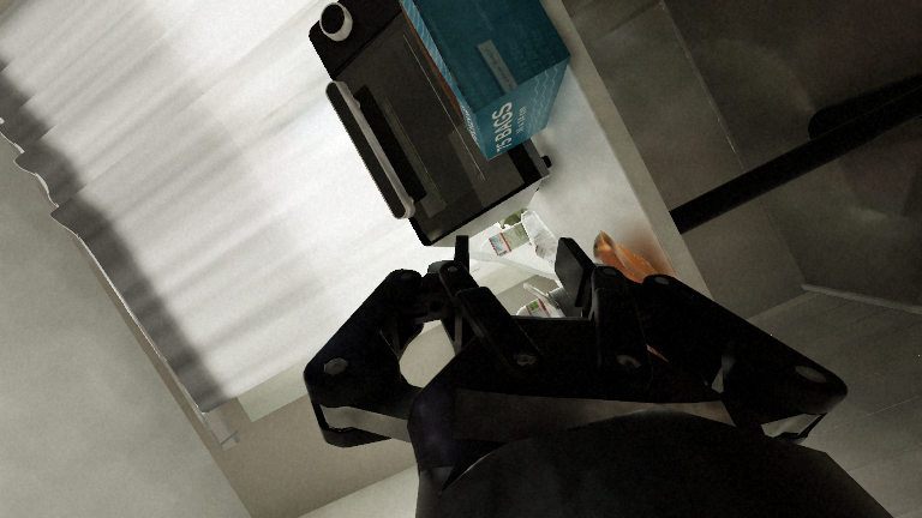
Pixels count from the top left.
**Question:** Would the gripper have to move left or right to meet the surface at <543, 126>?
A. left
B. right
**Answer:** B.

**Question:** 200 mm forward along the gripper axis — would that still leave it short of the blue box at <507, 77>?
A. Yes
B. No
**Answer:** B.

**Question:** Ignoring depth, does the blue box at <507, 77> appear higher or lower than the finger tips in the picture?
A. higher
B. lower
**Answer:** A.

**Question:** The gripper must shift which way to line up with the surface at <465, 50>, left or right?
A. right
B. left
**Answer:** B.

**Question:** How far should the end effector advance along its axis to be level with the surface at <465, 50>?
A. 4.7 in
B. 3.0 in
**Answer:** A.

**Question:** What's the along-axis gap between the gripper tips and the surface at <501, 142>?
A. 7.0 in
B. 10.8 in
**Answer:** A.

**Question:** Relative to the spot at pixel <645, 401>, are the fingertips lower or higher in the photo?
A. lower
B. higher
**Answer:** B.

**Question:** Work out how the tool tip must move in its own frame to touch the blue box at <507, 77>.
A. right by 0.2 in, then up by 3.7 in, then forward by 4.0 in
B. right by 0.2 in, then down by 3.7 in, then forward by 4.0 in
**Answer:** A.

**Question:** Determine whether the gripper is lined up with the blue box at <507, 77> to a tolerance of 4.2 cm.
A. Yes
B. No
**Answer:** B.

